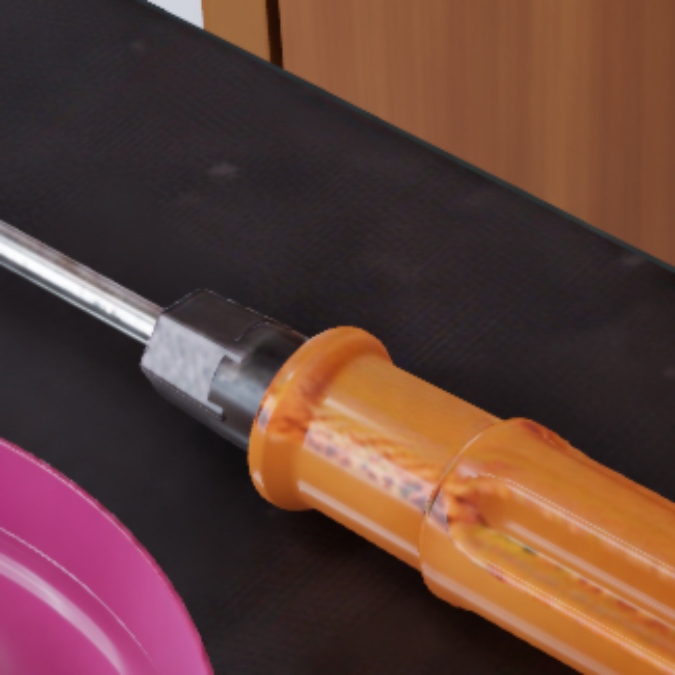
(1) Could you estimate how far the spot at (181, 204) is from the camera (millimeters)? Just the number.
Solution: 521
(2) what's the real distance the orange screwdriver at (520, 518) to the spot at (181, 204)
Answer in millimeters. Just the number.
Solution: 90
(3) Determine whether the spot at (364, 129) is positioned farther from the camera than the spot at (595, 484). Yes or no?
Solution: Yes
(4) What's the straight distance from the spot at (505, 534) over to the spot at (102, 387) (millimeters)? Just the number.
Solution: 66
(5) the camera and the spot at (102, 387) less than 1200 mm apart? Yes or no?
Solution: Yes
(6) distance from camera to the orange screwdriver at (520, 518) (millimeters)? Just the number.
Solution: 449
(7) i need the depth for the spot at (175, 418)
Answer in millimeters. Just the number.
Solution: 490
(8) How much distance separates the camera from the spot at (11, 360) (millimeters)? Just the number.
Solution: 500
